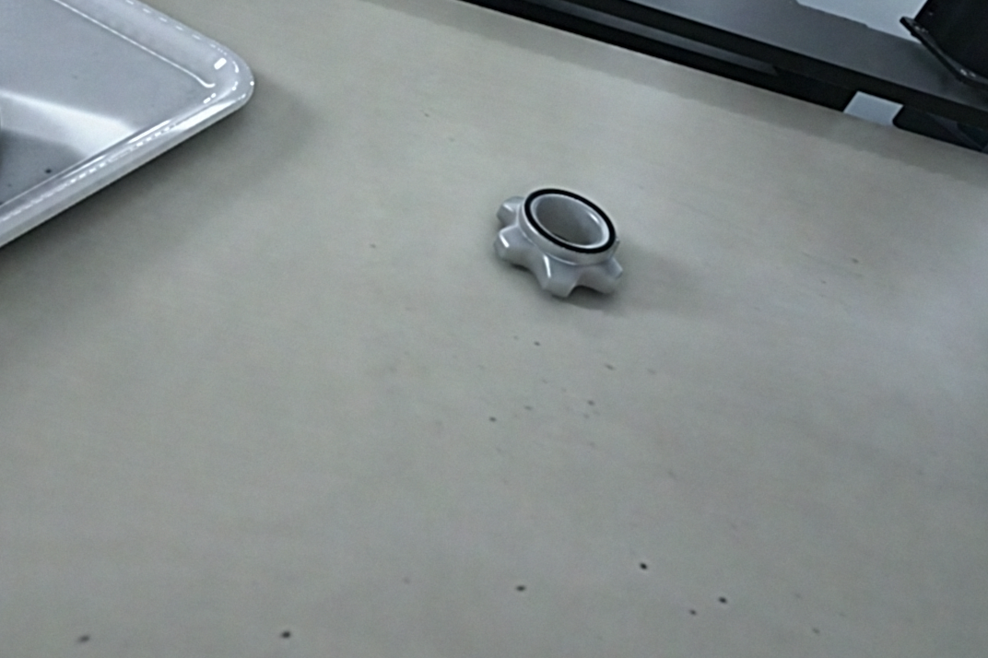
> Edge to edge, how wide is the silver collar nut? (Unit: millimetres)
47
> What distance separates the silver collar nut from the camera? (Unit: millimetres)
282
